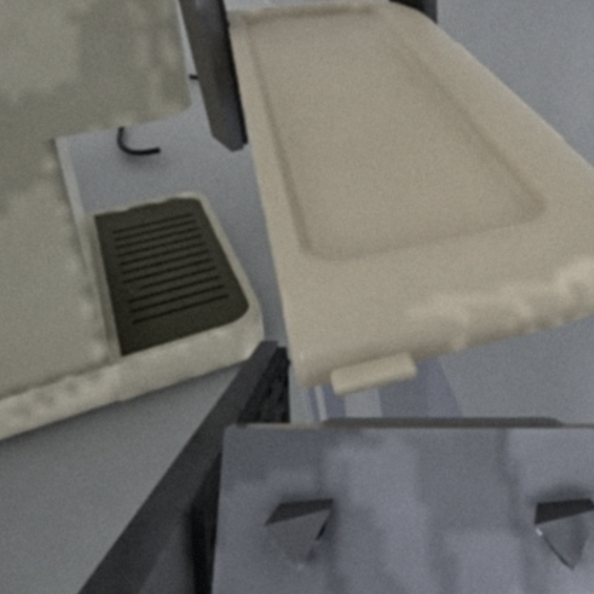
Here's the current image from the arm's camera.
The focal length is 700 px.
How far is the surface at column 225, row 352 from the water tank at column 439, row 249? (Unit: mm)
Answer: 368 mm.
How far into the scene is the water tank at column 439, row 249, counting from the camera? (Unit: mm)
Answer: 113 mm.
Answer this for the image: the surface at column 569, row 171 closer to the camera than the surface at column 225, row 352? Yes or no?
Answer: Yes.
How much farther from the camera is the surface at column 131, row 36 than the surface at column 158, row 522? (Unit: mm)
Answer: 239 mm.
Work out how far the surface at column 126, row 567 is from the camera's viewpoint. (Unit: mm)
Answer: 106 mm.
how far is it the surface at column 158, row 522 to the surface at column 12, row 220
(Unit: mm)
Answer: 311 mm.
How far away does the surface at column 544, row 245 sit from the point where this was shot? (Unit: mm)
Answer: 111 mm.
